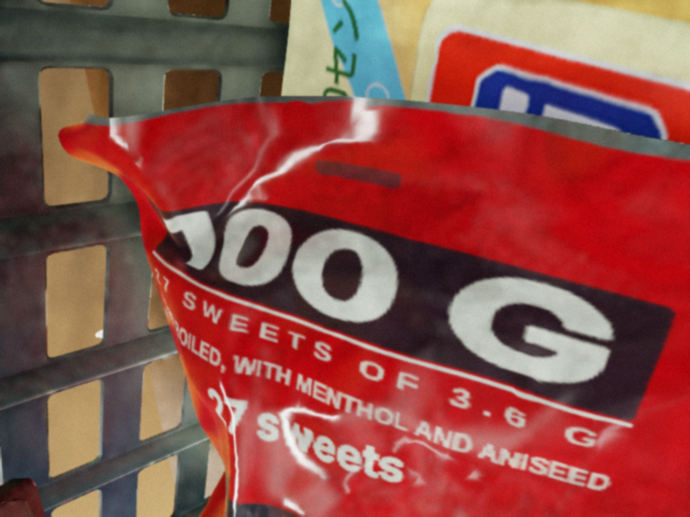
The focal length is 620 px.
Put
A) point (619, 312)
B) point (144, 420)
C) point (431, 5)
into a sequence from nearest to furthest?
point (619, 312), point (431, 5), point (144, 420)

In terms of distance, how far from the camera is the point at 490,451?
0.08 meters

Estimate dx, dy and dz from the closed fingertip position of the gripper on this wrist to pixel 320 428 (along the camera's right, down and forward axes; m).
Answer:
(-0.006, -0.013, 0.001)

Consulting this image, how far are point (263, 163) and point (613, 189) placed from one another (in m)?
0.05

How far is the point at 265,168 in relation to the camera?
9.3 centimetres

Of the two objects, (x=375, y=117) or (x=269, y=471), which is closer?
(x=375, y=117)

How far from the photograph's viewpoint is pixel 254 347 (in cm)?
9.5

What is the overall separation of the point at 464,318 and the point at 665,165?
0.093ft

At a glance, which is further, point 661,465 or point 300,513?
point 300,513

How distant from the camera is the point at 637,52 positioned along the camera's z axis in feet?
0.25

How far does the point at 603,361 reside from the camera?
0.07 m

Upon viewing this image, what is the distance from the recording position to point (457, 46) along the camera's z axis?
9.2 cm

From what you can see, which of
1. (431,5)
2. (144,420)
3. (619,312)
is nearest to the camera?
(619,312)

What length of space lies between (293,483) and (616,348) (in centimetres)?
5.6

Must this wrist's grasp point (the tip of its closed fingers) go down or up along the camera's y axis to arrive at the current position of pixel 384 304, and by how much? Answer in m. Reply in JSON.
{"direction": "up", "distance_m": 0.032}

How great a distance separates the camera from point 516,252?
76mm

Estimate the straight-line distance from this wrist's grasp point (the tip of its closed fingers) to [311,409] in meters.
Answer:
0.02

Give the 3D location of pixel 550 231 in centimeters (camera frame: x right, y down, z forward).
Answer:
(2.4, -0.3, 7.3)

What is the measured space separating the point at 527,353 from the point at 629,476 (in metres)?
0.02

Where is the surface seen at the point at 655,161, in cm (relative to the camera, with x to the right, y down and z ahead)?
(3.2, -1.0, 6.4)

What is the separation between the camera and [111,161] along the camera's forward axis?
0.09 meters

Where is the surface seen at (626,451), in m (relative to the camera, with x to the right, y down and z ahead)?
(0.034, 0.024, 0.076)

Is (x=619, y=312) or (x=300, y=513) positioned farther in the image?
(x=300, y=513)

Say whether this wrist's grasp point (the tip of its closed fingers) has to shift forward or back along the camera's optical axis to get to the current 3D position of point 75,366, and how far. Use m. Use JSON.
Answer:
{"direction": "forward", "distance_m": 0.044}

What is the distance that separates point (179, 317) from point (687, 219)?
0.247ft

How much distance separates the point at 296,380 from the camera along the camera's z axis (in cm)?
9.3

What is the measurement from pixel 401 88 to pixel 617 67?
0.03 meters
